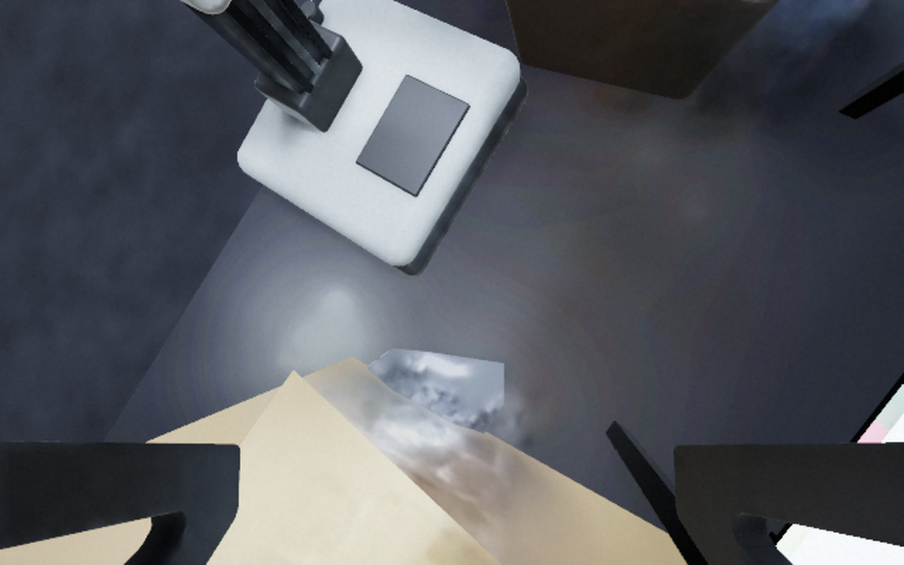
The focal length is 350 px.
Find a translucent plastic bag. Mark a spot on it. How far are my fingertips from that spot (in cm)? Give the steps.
Where the fingertips would meet: pixel (456, 478), depth: about 7.2 cm
Translucent plastic bag: pixel (425, 380), depth: about 76.9 cm
Ahead = object depth - fingertip depth = 76.9 - 7.2 = 69.7 cm
Right of the fingertips: about -5.9 cm
Down from the fingertips: about 17.6 cm
Total distance = sqrt(ahead^2 + right^2 + down^2) = sqrt(69.7^2 + (-5.9)^2 + 17.6^2) = 72.1 cm
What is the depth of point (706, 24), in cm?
55.1
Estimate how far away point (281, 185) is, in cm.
73.1
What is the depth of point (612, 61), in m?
0.707
